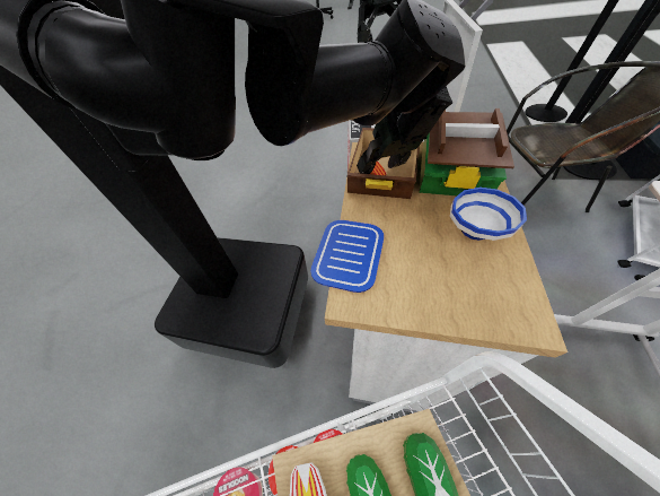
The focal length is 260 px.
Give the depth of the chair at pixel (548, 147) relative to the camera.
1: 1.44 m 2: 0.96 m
1
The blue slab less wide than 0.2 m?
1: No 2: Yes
2
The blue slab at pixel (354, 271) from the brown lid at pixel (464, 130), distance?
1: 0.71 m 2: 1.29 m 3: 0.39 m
3
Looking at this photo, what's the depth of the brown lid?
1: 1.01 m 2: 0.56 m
2
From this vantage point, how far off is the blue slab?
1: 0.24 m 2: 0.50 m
2
